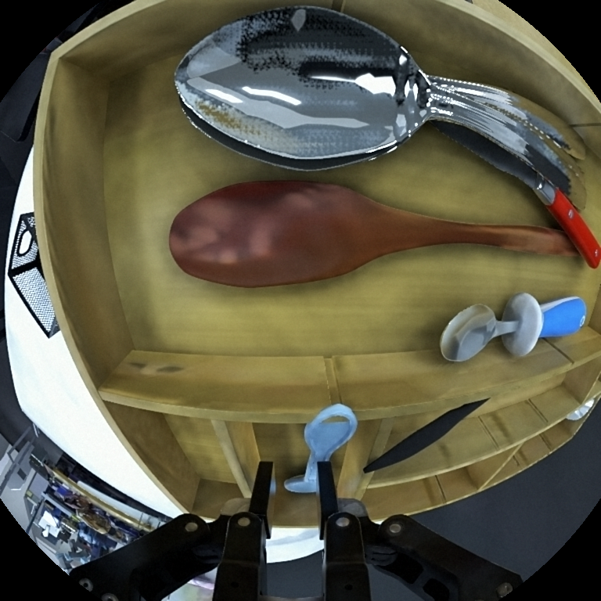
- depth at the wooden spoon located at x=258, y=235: 87 mm
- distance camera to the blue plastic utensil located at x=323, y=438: 92 mm
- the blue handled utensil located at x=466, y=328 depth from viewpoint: 91 mm
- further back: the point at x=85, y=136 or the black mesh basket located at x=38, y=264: the black mesh basket located at x=38, y=264
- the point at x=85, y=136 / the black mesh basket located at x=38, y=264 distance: 309 mm
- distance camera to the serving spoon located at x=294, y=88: 60 mm
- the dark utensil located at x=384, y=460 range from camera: 90 mm
